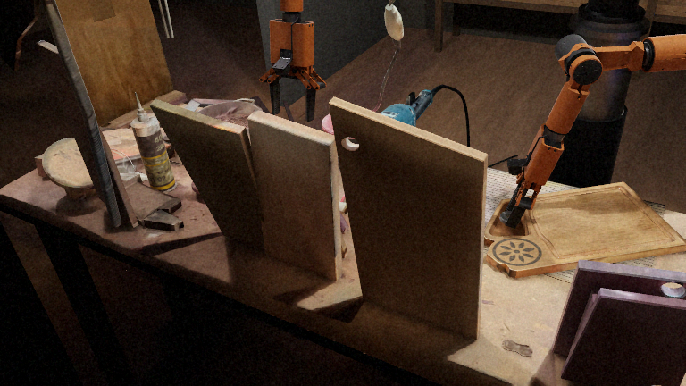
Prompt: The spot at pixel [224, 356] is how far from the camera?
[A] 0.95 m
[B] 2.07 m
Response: B

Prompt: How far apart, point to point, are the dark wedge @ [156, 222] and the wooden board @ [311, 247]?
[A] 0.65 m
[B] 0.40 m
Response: B

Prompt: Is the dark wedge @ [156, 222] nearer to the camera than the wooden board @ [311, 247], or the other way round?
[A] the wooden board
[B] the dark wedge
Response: A

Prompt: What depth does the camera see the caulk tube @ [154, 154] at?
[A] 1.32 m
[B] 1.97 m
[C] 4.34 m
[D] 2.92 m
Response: A

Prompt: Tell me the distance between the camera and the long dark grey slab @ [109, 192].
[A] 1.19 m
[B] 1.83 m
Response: A

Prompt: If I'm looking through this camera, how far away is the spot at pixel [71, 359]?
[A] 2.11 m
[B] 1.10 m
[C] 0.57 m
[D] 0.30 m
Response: A

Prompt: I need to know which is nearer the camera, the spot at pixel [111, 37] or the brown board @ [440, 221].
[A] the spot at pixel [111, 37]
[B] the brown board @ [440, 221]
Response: B

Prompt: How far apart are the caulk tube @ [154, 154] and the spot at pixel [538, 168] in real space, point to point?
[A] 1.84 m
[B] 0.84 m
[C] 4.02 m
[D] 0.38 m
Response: B

